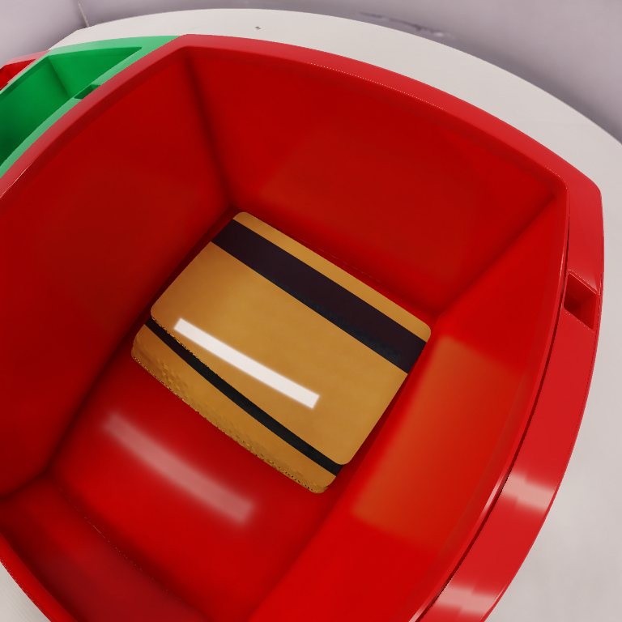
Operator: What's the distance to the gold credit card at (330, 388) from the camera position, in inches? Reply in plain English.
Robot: 3.8in.
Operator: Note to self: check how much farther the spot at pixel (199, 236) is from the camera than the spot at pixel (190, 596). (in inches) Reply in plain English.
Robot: About 2.0in.
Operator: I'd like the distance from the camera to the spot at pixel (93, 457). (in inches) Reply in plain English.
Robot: I'd say 3.7in.
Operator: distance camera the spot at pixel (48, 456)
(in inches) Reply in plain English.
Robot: Looks like 3.6in.
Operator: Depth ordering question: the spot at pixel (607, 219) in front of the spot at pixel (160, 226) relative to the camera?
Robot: No
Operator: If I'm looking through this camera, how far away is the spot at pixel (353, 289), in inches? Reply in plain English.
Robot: I'd say 4.3in.
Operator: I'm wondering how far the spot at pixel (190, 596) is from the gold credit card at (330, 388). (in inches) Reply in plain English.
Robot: That's roughly 3.7in.
